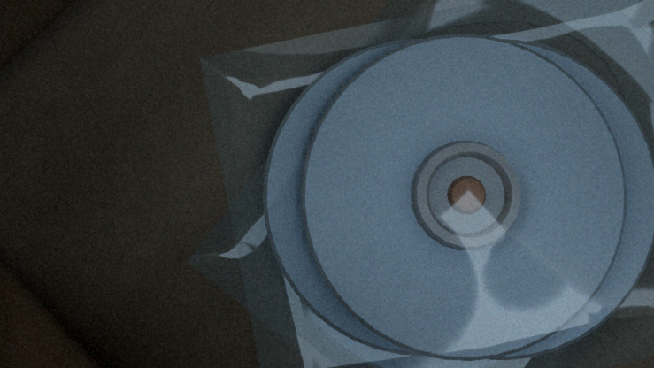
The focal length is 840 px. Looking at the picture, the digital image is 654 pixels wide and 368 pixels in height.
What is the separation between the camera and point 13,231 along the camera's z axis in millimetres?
205

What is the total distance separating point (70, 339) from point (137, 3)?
0.274ft

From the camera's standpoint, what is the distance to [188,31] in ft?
0.68

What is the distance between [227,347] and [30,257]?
5.3 centimetres

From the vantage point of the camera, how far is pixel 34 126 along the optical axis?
0.677 feet

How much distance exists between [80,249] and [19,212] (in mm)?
17

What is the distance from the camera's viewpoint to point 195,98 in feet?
0.68

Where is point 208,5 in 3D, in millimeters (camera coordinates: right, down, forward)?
(-29, -44, 209)

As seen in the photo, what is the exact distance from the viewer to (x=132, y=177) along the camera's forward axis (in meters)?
0.21

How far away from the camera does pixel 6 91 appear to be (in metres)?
0.21

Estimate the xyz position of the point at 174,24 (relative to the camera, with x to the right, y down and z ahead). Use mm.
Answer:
(-38, -40, 208)

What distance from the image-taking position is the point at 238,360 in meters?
0.20

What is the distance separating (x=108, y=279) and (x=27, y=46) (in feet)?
0.20

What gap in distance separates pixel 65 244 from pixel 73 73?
0.138 feet

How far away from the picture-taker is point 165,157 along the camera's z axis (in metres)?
0.21

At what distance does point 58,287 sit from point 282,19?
0.09 metres

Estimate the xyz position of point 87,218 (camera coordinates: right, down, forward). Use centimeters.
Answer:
(-5.9, 0.8, 20.5)

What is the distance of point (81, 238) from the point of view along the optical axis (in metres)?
0.20
